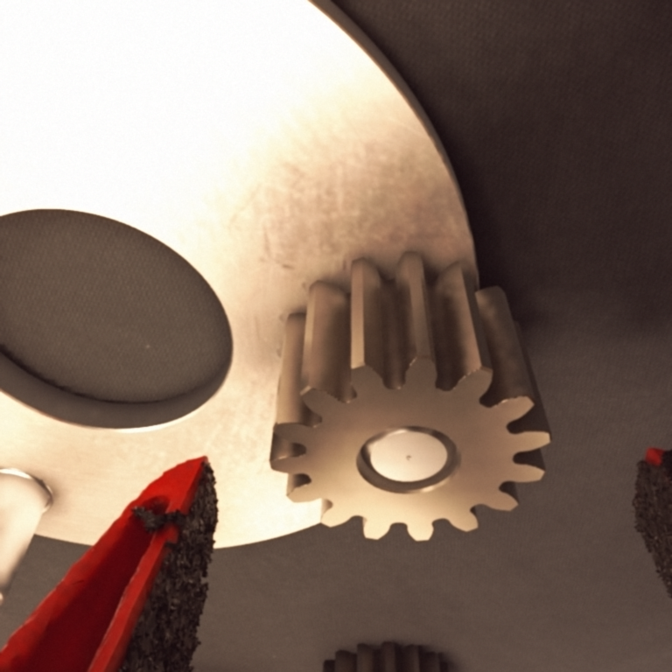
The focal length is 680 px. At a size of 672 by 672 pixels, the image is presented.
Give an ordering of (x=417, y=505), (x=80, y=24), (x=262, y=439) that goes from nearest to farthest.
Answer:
(x=80, y=24) < (x=417, y=505) < (x=262, y=439)

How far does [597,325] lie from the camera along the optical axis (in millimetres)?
127

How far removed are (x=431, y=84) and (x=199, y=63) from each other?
0.033 metres

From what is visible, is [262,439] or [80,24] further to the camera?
[262,439]

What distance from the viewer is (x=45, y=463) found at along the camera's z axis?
0.474 feet

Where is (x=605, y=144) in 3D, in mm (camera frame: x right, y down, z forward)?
(42, -29, 104)

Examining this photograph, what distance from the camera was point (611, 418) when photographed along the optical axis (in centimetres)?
14.3

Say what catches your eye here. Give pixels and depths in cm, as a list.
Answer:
- gear (378, 358): 9.2 cm

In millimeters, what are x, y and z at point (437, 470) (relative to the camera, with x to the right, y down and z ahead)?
(15, 21, 103)

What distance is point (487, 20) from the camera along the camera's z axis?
93 millimetres

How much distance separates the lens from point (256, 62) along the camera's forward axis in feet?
0.294

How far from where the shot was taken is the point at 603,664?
0.706ft

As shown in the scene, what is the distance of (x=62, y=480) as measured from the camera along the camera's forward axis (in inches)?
5.83

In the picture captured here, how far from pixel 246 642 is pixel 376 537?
12.1 cm

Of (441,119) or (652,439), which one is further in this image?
(652,439)

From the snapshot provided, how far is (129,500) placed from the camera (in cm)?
15.2

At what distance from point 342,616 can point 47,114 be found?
0.527 ft

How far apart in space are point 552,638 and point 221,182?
0.176 metres
